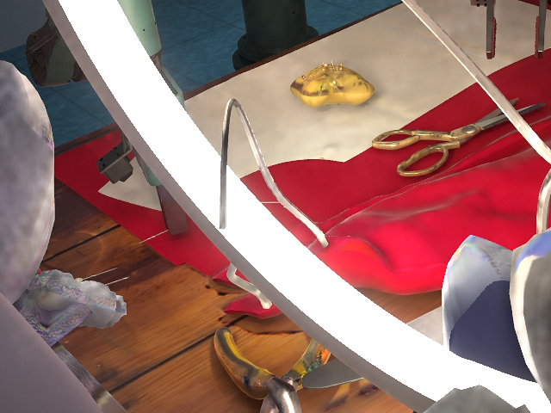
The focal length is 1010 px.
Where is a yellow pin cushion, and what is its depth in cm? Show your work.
Position in the image: (342, 93)
Edge pixels: (290, 87), (370, 82)
Apparent span = sqrt((370 - 290)^2 + (87 - 82)^2) = 80 px
Actual span ≈ 9.1 cm
Distance = focal length * actual span / apparent span = 1010 * 9.1 / 80 = 114.9 cm
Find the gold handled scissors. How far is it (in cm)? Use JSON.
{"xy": [458, 134], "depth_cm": 103.8}
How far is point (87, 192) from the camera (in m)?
1.051
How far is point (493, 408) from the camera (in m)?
0.434
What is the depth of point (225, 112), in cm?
68.2
